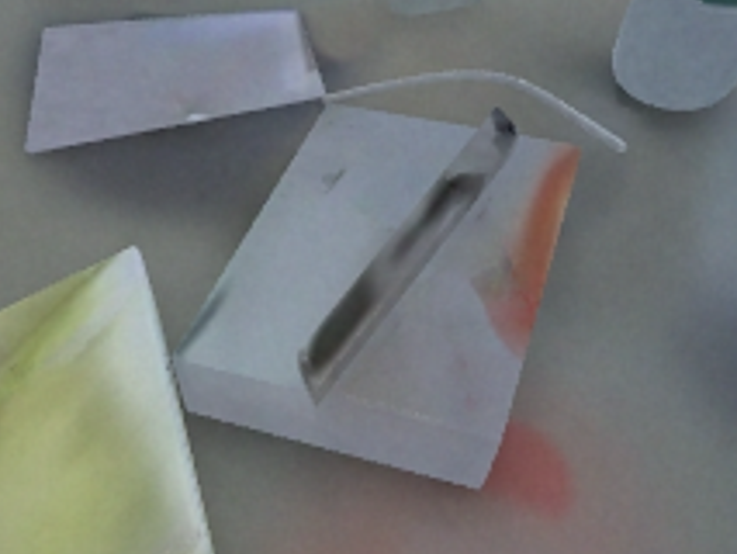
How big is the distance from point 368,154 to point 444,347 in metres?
0.100

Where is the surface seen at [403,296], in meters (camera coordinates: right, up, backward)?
(0.011, -0.008, -0.257)

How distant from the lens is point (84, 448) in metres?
0.202

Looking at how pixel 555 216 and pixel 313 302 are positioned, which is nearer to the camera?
pixel 313 302

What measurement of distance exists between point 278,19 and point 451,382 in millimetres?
282

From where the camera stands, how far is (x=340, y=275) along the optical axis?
10.31 inches

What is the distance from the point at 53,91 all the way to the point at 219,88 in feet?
0.293

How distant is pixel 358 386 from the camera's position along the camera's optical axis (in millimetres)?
232

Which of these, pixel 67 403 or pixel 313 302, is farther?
pixel 313 302

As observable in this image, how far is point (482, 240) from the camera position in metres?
0.276

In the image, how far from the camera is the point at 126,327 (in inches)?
9.08

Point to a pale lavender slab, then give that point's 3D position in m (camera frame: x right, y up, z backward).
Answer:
(133,81), at (-0.129, 0.105, -0.389)

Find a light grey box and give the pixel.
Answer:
(410, 396)

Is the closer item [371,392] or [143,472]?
[143,472]

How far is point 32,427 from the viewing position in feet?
0.672

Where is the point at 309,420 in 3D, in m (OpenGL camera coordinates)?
(-0.021, -0.050, -0.243)

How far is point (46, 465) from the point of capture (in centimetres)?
19.7

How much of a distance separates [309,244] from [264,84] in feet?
0.504

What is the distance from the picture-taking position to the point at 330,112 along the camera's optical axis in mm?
323
